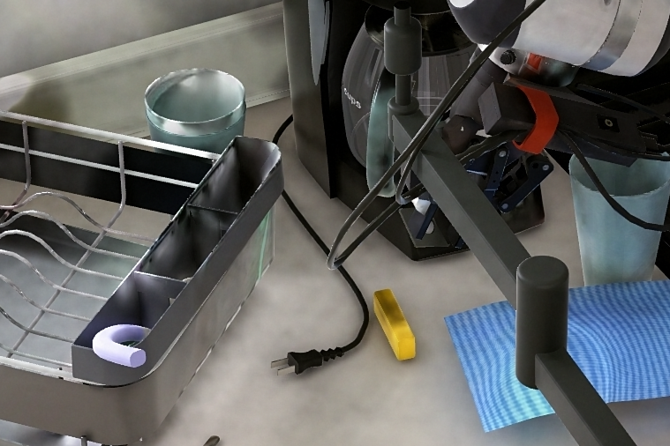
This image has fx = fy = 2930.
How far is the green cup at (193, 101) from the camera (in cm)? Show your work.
Actual size: about 9.0 cm
Opposite edges: (144, 101), (244, 101)
Size in pixels = 244 - 144 = 100 px
Distance from the camera = focal length * actual size / size in pixels = 2930 * 9.0 / 100 = 263.7 cm
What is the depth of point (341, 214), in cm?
265.3
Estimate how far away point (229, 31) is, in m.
2.754
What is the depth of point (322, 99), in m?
2.608
